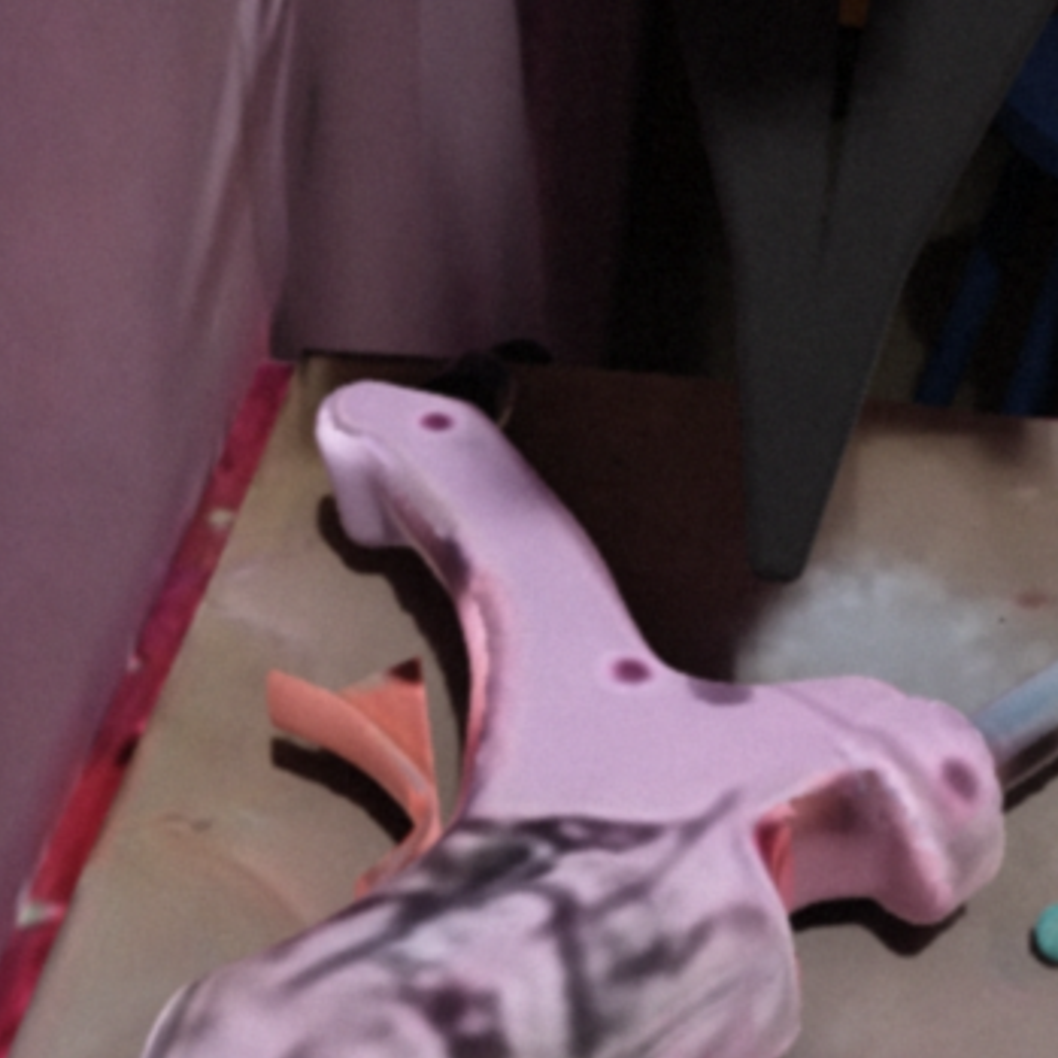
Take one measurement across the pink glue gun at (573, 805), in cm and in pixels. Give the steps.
True span ≈ 8.3 cm
Opposite edges: (273, 724), (953, 909)
Span in the image = √((953 − 273)² + (909 − 724)²) = 705 px
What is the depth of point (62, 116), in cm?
21.7
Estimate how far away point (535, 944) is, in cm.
18.8
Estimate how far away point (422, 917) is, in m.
0.190
